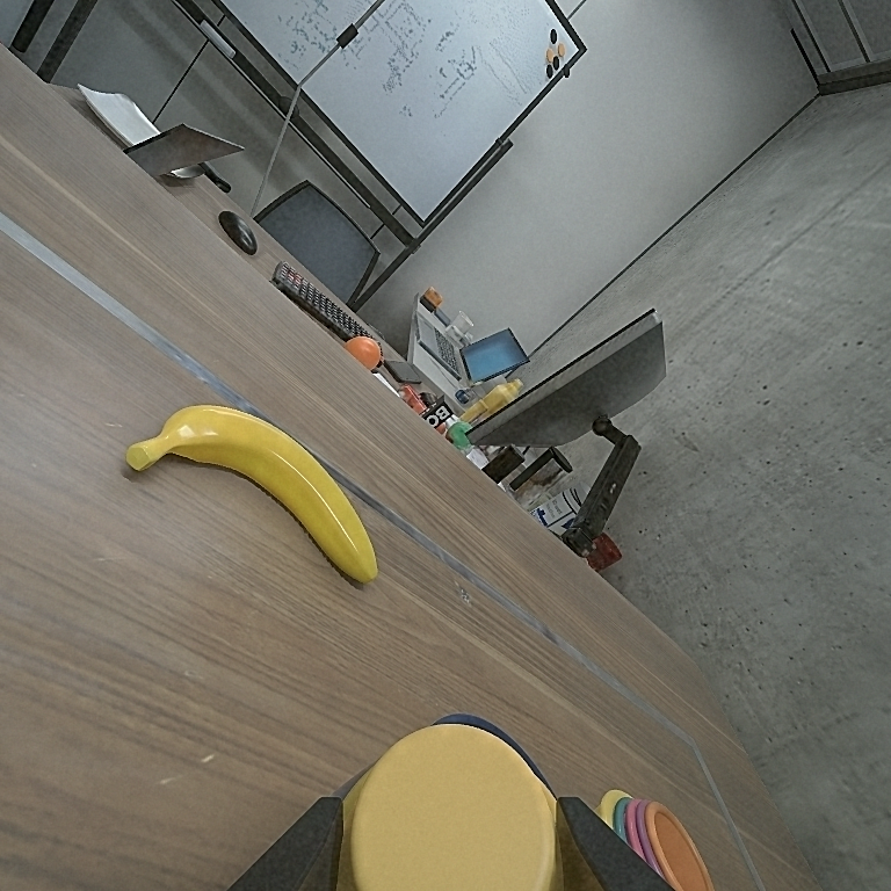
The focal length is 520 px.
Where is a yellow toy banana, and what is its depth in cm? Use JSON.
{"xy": [274, 458], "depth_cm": 33.6}
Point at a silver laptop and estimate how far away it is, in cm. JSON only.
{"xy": [485, 363], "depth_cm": 183.3}
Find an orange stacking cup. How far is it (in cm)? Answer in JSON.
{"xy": [661, 825], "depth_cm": 32.8}
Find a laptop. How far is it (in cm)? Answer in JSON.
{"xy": [159, 160], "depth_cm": 69.9}
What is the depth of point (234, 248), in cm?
108.4
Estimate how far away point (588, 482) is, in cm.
154.5
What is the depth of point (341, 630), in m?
0.318
